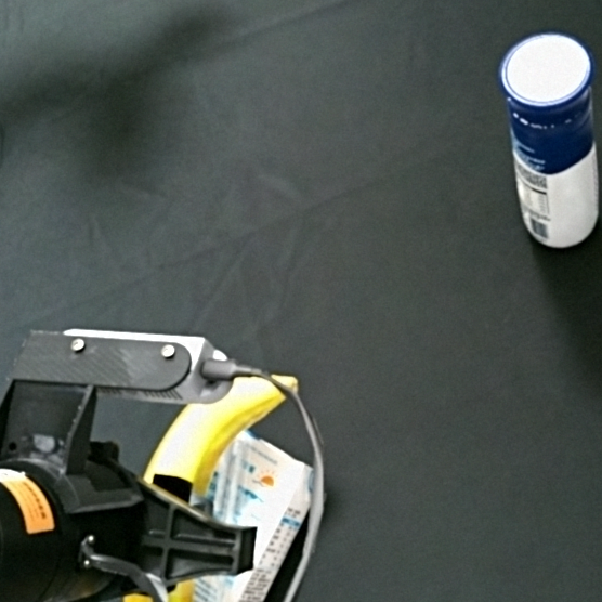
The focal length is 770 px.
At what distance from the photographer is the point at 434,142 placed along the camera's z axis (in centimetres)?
59.1

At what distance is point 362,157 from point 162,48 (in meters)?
0.247

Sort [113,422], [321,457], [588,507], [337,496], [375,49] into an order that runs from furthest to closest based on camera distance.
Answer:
[375,49] → [113,422] → [337,496] → [588,507] → [321,457]

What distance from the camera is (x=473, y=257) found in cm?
54.5

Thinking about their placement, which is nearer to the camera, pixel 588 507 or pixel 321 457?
pixel 321 457

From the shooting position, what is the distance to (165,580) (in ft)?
1.207

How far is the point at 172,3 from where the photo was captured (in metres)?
0.747

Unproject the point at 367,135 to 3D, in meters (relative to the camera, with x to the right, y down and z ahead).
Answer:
(0.054, -0.134, 0.615)

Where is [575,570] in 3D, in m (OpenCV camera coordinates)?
(0.162, 0.158, 0.452)

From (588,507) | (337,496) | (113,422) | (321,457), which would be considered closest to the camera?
(321,457)

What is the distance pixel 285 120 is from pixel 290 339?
0.195 m

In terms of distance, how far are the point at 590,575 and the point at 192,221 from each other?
39.3 cm

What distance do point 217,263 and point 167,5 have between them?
29.4cm

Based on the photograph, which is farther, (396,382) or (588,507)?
(396,382)

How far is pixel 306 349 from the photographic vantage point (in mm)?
564

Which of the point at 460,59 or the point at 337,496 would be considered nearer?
the point at 337,496

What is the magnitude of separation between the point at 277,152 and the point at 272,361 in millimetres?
180

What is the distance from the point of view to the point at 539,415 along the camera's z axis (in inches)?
19.30

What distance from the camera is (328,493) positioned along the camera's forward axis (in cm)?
52.1

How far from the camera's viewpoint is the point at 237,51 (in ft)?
2.283

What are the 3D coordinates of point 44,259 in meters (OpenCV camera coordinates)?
(-0.213, -0.037, 0.678)

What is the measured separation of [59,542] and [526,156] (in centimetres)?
30.2

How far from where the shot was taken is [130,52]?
740mm
